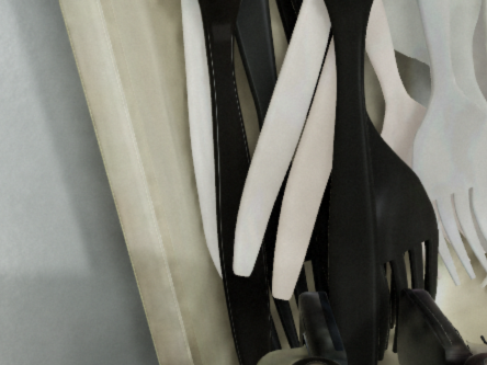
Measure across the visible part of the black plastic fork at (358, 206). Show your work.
Physical size ≈ 1.2 cm
Endpoints: (330, 206), (376, 206)
Size in pixels = 376 - 330 = 46 px
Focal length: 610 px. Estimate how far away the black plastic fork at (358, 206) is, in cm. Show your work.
Distance = focal length * physical size / size in pixels = 610 * 1.2 / 46 = 15.9 cm
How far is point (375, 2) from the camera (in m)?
0.17
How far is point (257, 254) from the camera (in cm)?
17.1
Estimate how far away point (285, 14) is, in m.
0.17
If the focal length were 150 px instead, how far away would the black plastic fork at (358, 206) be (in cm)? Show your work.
Distance = focal length * physical size / size in pixels = 150 * 1.2 / 46 = 3.9 cm
